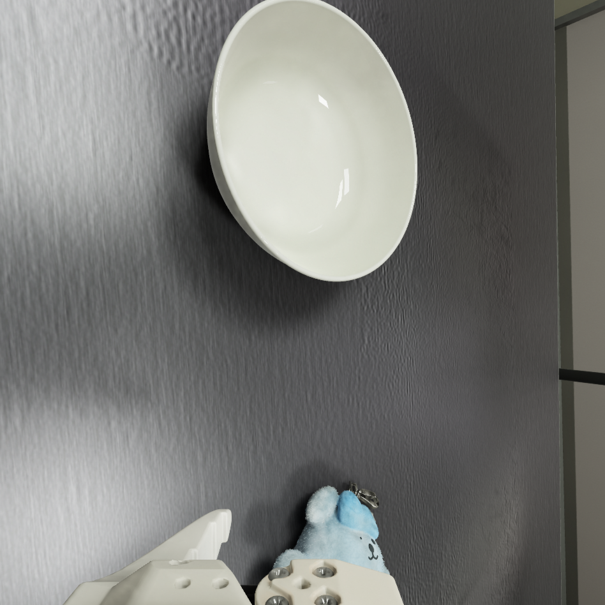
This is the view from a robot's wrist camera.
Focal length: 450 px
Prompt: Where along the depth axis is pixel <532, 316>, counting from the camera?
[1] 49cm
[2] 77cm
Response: 1

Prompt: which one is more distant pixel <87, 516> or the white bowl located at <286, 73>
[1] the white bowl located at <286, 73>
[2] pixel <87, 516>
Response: 1

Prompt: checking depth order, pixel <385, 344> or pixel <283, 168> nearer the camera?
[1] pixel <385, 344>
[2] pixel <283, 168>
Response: 2

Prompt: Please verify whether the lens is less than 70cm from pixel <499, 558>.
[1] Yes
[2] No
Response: 1

